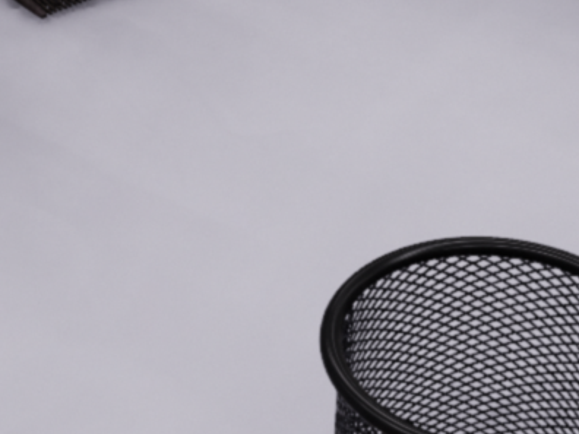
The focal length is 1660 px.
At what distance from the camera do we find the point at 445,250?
1.484 feet

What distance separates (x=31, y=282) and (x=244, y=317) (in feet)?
0.26

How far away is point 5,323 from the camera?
581 millimetres

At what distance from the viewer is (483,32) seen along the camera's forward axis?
765mm

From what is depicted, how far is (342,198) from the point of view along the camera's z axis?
2.134ft

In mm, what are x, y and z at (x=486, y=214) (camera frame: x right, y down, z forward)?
(77, -1, 644)

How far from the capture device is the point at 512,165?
0.67 m

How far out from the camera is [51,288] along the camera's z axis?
23.55 inches

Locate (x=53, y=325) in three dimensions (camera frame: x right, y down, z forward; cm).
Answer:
(-8.2, 3.8, 58.1)

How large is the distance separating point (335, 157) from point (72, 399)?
177 mm

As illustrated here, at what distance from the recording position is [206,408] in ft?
1.79

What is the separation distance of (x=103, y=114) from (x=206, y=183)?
0.07 m

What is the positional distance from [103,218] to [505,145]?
0.17 metres

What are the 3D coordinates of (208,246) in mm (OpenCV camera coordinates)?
(-30, 11, 622)

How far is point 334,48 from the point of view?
75.0cm

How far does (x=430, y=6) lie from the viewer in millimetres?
785
